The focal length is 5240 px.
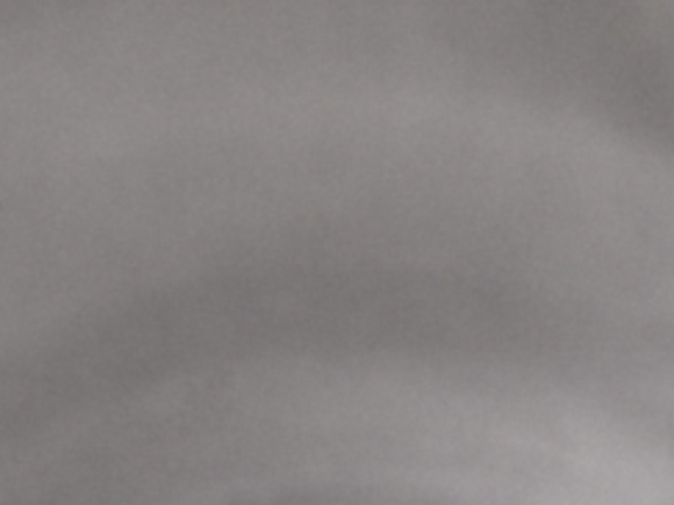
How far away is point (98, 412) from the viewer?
492 millimetres

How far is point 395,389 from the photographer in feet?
1.625

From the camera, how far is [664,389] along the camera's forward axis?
48.7 cm

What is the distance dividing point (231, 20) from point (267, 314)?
3.3 centimetres

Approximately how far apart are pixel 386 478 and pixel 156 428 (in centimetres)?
2.2

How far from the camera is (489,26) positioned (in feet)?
1.560

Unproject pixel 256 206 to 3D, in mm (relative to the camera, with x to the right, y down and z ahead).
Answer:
(-8, -4, 491)

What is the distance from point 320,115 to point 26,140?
0.028 meters

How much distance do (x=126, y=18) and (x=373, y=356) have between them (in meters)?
0.044

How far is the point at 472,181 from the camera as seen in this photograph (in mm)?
488

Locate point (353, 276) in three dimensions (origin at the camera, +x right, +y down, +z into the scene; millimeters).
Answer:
(2, 2, 494)

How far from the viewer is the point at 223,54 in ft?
1.573

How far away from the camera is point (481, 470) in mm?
493

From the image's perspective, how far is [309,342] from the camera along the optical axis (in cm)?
49.6

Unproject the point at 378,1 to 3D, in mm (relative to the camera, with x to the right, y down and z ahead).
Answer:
(4, -23, 476)

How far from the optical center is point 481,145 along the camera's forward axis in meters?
0.485
